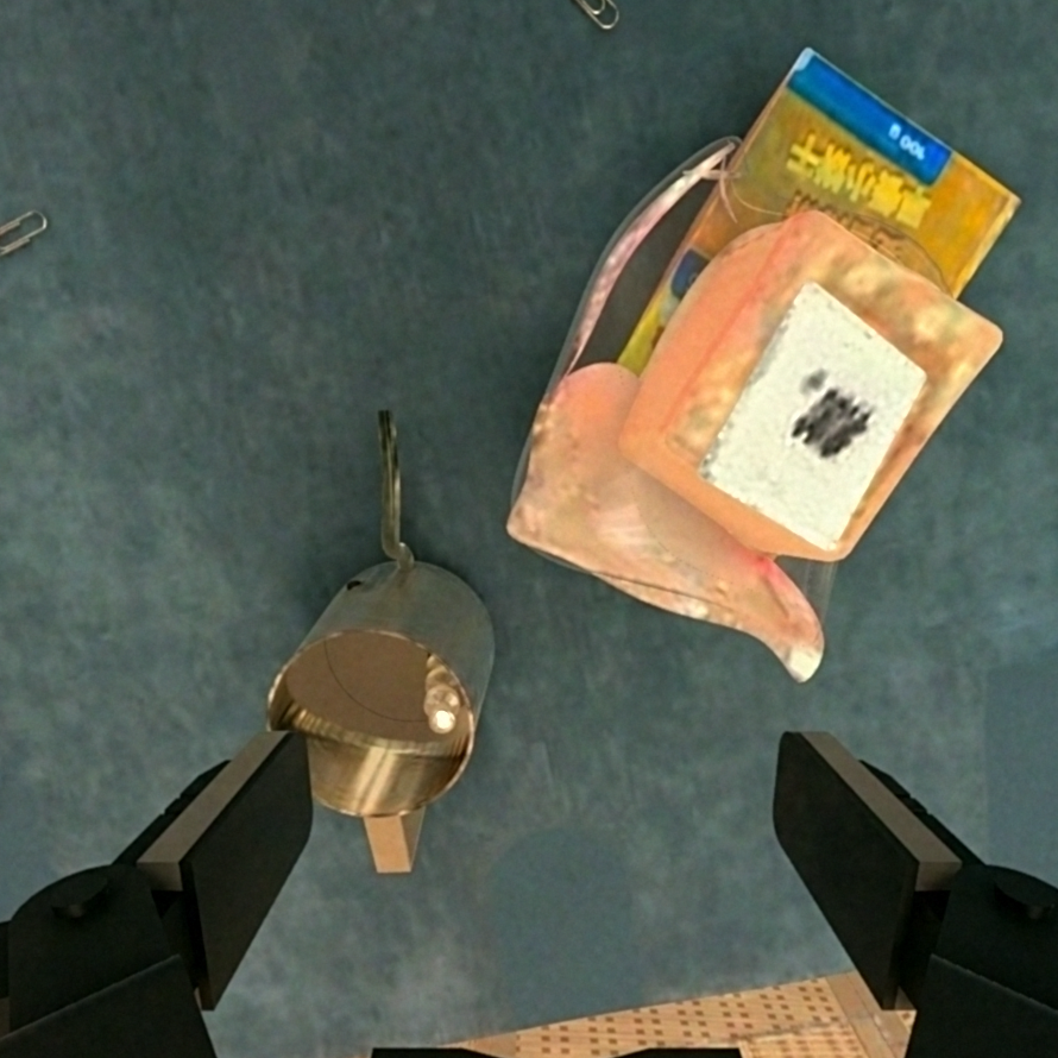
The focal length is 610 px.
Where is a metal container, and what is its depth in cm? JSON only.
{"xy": [359, 642], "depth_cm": 26.5}
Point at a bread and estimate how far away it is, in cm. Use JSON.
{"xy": [726, 347], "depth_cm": 16.8}
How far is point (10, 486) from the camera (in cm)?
25.0
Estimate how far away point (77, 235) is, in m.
0.227
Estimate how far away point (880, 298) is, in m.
0.164
